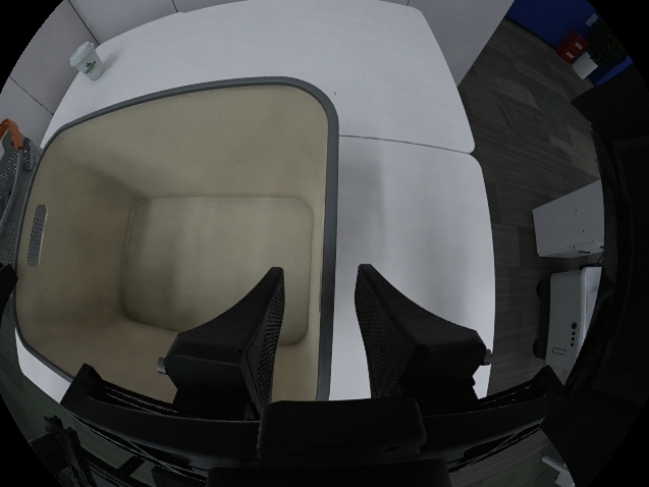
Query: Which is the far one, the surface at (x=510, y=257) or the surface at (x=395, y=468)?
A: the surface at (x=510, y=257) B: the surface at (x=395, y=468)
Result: A
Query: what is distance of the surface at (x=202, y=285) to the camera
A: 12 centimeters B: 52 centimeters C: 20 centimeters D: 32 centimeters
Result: D
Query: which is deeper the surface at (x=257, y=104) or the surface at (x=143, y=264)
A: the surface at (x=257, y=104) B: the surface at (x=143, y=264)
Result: B
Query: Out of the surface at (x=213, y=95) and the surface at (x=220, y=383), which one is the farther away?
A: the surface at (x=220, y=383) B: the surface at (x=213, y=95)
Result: B
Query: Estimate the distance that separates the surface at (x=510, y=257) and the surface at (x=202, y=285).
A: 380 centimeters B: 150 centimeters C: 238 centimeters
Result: B
